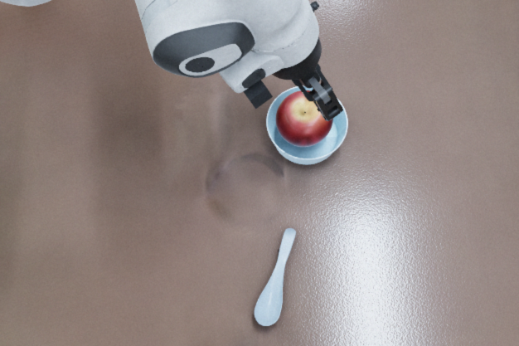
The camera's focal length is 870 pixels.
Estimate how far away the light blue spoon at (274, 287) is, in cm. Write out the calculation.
Physical size ~ 14.4 cm
Edges: (262, 325), (294, 229)
Size in pixels = sqrt((294 - 262)**2 + (325 - 229)**2) = 101 px
Depth = focal length * physical size / size in pixels = 870 * 14.4 / 101 = 124.0 cm
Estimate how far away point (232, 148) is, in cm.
128.4
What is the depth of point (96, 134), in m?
1.291
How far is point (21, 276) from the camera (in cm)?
120.8
